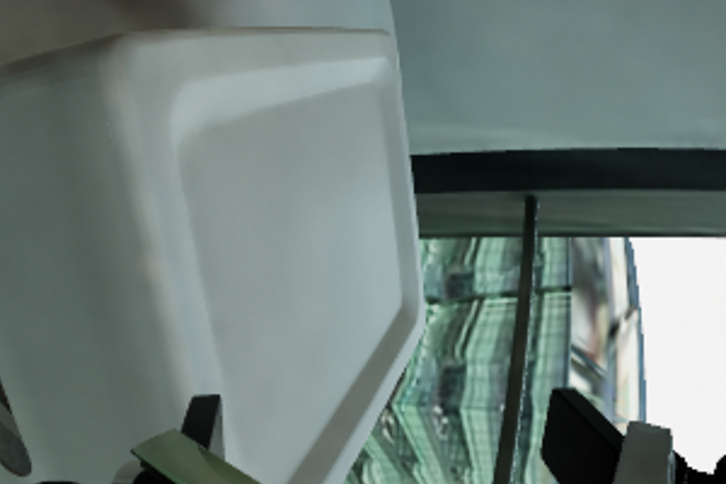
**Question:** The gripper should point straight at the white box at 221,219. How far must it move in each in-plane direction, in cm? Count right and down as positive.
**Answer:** [-5.0, -3.3]

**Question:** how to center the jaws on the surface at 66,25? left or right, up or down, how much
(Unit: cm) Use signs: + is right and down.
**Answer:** [-16.2, -14.4]

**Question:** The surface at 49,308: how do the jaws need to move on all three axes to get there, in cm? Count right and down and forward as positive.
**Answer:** [-11.7, -0.6, 7.6]

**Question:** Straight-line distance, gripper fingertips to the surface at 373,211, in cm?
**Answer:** 30.5

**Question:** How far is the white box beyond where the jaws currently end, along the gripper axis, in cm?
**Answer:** 11.4

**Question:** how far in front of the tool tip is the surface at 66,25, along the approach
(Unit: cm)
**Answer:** 26.1

